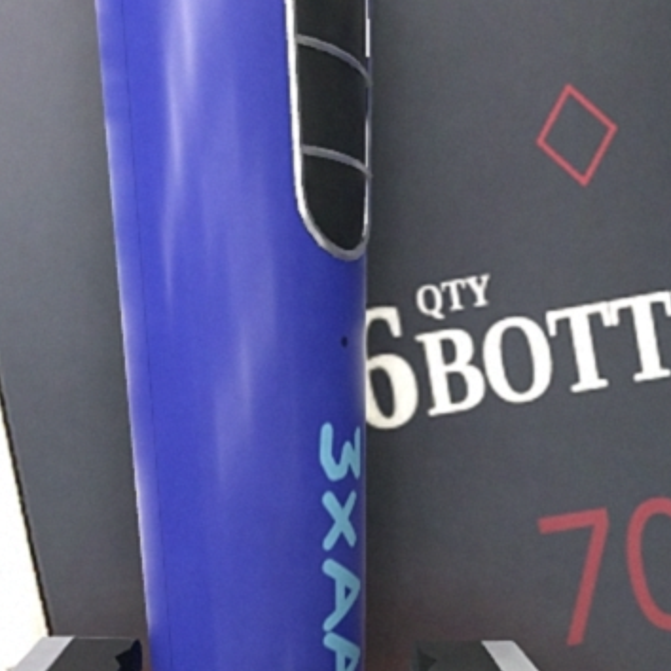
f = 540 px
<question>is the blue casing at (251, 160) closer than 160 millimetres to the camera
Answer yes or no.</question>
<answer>Yes</answer>
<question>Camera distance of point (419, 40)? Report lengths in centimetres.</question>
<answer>It's roughly 10.8 centimetres from the lens.</answer>
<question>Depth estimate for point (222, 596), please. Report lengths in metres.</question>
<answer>Point (222, 596) sits about 0.065 metres away.</answer>
